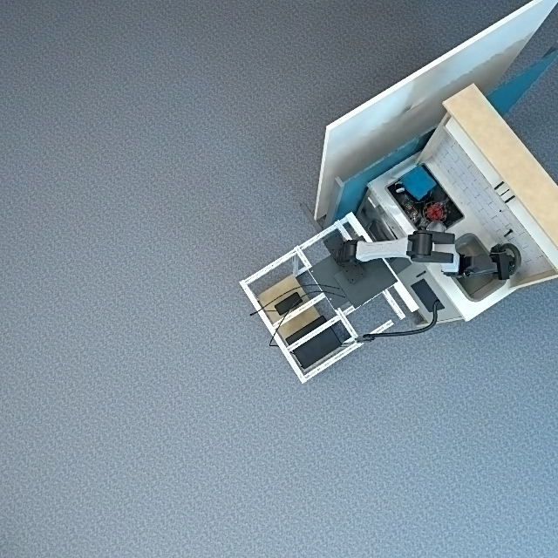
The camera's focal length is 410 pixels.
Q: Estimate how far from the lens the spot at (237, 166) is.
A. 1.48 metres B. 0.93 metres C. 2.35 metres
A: C.
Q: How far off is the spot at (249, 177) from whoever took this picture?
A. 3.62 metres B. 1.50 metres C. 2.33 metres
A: C.
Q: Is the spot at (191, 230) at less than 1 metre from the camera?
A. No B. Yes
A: A.
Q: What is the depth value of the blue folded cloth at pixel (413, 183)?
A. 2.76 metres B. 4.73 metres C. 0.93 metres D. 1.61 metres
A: D.
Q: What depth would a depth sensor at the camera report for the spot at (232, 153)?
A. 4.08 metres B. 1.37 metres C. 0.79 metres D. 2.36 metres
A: D.
